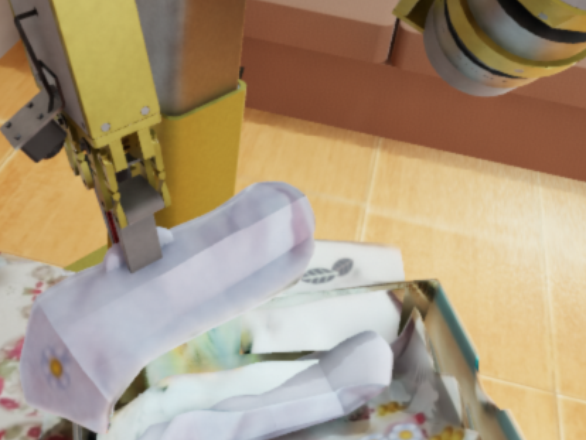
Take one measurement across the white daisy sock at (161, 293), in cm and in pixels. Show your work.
Physical size ≈ 22.7 cm
Opposite edges: (25, 401), (296, 188)
Size in the image = sqrt((296 - 25)^2 + (401 - 188)^2) = 345 px
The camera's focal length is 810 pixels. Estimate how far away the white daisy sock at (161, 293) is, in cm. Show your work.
Distance from the camera = focal length * physical size / size in the image = 810 * 22.7 / 345 = 53.3 cm
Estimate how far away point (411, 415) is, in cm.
72.6
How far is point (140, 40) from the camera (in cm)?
41.1
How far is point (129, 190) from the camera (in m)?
0.479
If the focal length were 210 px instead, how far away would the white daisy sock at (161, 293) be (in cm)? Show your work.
Distance from the camera = focal length * physical size / size in the image = 210 * 22.7 / 345 = 13.8 cm
